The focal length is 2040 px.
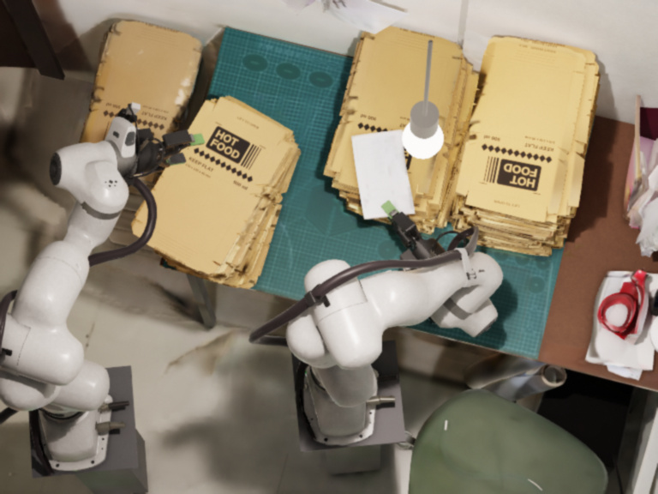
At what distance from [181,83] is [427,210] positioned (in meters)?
0.758

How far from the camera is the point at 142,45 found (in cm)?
496.5

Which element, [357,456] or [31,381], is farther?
[357,456]

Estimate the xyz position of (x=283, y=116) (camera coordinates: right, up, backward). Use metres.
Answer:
(-0.109, 0.309, -4.832)

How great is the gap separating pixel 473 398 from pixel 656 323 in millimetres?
572

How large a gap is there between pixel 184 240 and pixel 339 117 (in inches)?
20.13

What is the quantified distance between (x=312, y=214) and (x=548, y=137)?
0.658 meters

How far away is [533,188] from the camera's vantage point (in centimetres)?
436.2

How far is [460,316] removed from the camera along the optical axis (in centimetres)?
431.3

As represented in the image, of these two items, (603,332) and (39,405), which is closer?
(39,405)

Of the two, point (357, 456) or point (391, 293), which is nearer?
point (391, 293)

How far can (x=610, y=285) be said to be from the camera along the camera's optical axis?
469.4cm

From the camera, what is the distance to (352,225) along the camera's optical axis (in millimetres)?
4762

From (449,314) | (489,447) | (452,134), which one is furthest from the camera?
(489,447)

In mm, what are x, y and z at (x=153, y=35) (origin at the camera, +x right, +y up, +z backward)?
(-427, 515, -4971)

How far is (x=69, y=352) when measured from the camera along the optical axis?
3977 millimetres

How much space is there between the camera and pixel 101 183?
4188 millimetres

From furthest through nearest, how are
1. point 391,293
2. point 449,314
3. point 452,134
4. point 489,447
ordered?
point 489,447 → point 452,134 → point 449,314 → point 391,293

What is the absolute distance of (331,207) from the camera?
187.94 inches

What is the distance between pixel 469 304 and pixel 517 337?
42.2cm

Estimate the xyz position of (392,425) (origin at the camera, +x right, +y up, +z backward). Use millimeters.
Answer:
(145, -406, -4637)

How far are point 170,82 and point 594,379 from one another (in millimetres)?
1271

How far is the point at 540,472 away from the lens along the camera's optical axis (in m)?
4.867
